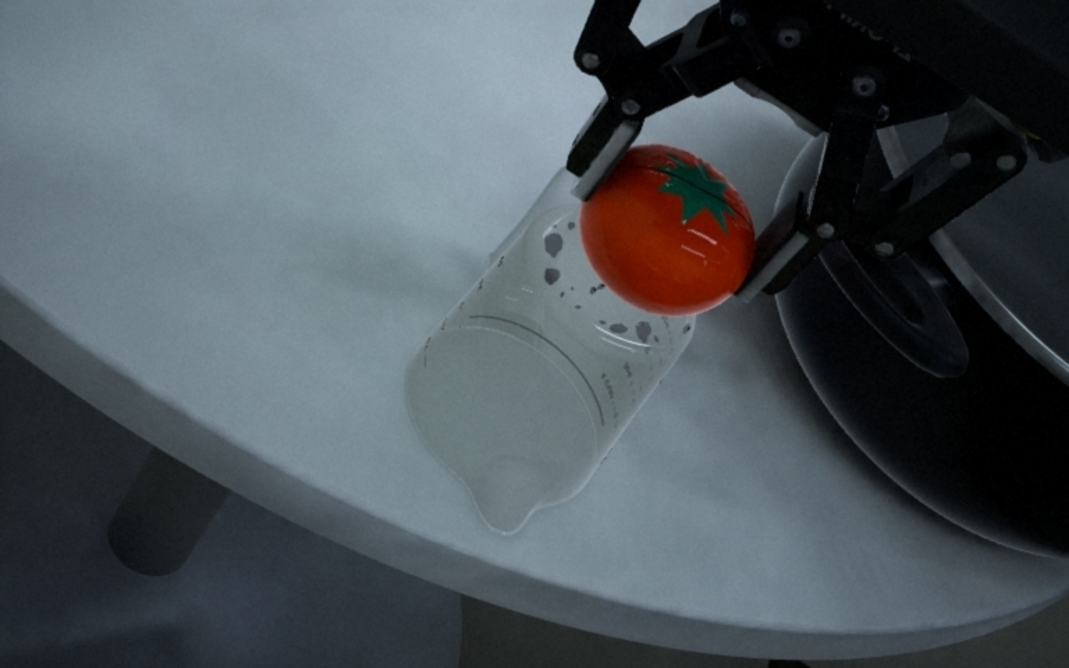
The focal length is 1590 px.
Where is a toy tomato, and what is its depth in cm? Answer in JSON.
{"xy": [636, 220], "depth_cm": 49.5}
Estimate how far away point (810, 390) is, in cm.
69.2
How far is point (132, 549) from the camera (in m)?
1.296
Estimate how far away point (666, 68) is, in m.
0.469
